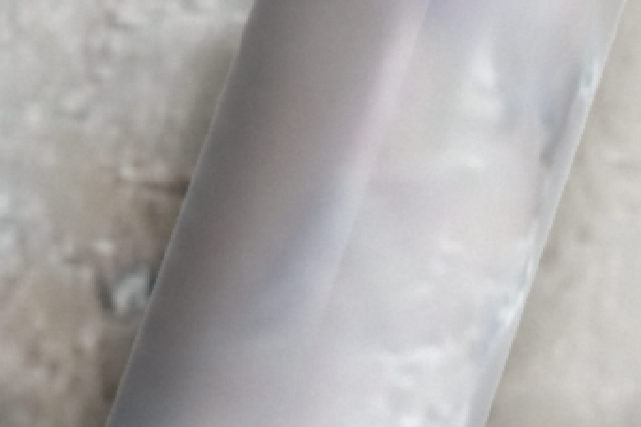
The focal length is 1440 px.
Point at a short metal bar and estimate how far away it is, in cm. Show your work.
Position in the image: (348, 301)
Endpoints: (176, 220), (514, 332)
Apparent span = √((514 − 176)² + (332 − 220)²) = 356 px
True span ≈ 2.7 cm
Distance from the camera = focal length × true span / apparent span = 1440 × 2.7 / 356 = 10.9 cm
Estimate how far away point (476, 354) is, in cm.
10.6
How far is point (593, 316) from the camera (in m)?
0.125
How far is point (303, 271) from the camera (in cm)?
10.2
